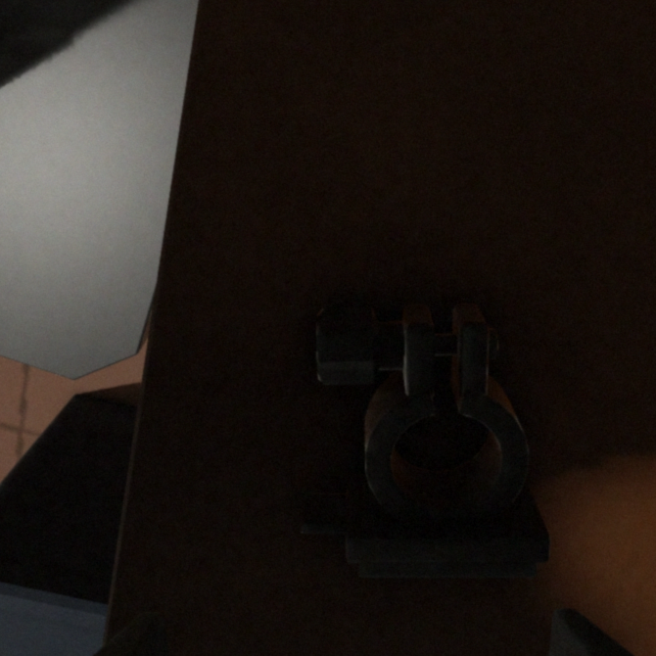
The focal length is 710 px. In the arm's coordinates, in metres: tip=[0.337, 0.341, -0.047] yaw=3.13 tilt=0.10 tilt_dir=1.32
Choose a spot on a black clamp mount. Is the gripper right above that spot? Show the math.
Black clamp mount: at (492, 523)
Where the gripper would land: (357, 558)
Gap right in the picture: about 0.023 m
Gap up in the picture: about 0.003 m
Picture right, in the arm's axes = (cos(yaw), sin(yaw)) = (cos(3.13), sin(3.13)) = (-1.000, 0.012)
Picture up, in the arm's axes = (-sin(yaw), cos(yaw)) = (-0.012, -1.000)
Move = gap right * picture right + gap up * picture up = 0.023 * (-1.000, 0.012) + 0.003 * (-0.012, -1.000) = (-0.023, -0.003) m
Goal = tip + move = (0.337, 0.341) + (-0.023, -0.003) = (0.314, 0.338) m
Length of the move = sqrt((-0.023)^2 + (-0.003)^2) = 0.023 m
Lined up (within 0.02 m)? 0.023 >= 0.02, so no
